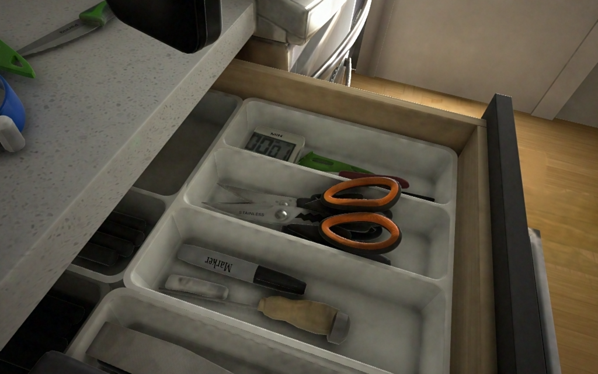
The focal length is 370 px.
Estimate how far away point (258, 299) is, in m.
0.363
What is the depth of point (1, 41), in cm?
31.6
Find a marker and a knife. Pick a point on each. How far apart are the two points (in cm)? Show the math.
Marker: pixel (265, 273), depth ≈ 35.9 cm
Knife: pixel (58, 36), depth ≈ 33.9 cm
Gap across the image ≈ 29.4 cm
Depth gap = 35.9 - 33.9 = 2.0 cm
Distance = sqrt(gap across the image^2 + depth gap^2) = sqrt(29.4^2 + 2.0^2) = 29.5 cm
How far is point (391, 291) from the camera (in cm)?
36.3
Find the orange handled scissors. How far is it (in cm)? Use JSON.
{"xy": [307, 225], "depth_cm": 37.2}
